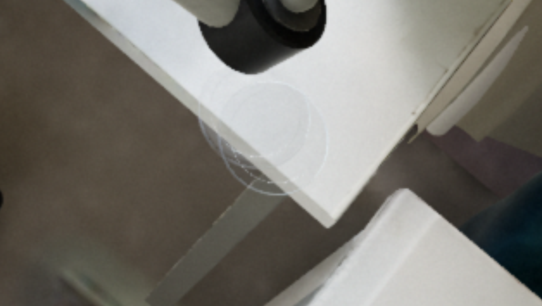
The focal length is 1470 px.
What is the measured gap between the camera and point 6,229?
2.344 m

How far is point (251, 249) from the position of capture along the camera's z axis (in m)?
2.445

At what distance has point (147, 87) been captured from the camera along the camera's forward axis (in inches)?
97.65

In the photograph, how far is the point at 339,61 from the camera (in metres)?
1.645

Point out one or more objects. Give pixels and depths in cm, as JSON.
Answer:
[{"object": "clear plastic lid", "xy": [285, 125], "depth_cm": 158.9}]

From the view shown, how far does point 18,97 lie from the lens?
2413 millimetres

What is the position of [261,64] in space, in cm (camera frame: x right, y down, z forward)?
(-0.7, -6.8, 114.5)

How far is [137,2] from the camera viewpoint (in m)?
1.599

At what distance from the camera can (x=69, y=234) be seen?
7.774ft

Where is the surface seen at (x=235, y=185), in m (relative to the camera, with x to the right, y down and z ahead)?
(-0.059, 0.055, 2.471)

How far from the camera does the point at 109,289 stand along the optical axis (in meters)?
2.361
